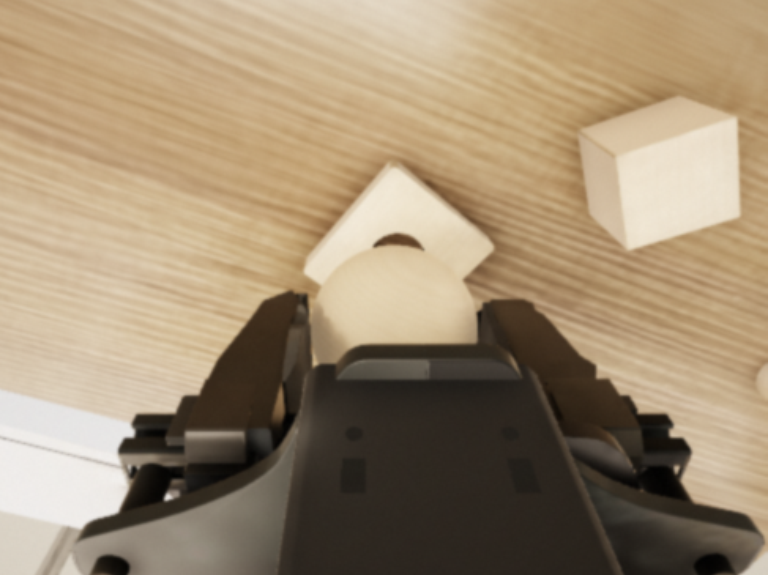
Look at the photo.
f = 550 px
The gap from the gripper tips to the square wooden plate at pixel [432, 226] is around 2 inches.
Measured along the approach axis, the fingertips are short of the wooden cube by 1 inch.
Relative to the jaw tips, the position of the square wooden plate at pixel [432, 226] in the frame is higher.
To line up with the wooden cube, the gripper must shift right.
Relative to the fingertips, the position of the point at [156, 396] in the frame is lower.
